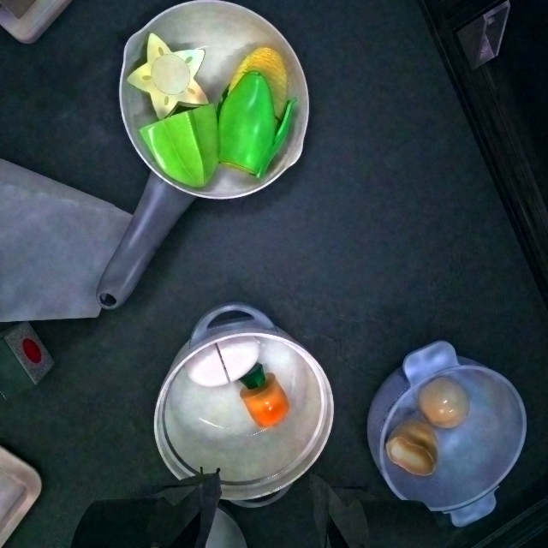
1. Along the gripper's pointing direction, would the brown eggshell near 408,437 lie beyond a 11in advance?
nope
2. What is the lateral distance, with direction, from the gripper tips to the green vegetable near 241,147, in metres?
Roughly 0.016m to the left.
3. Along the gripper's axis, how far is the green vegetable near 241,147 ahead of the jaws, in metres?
It's 0.060m.
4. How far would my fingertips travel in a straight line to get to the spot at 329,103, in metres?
I'd put it at 0.252m.
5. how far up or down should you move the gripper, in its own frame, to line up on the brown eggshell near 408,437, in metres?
It's 0.026m down in the gripper's frame.
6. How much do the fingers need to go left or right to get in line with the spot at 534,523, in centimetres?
Around 24.7cm to the right.
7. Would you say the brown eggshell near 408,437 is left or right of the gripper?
From what I can see, right.
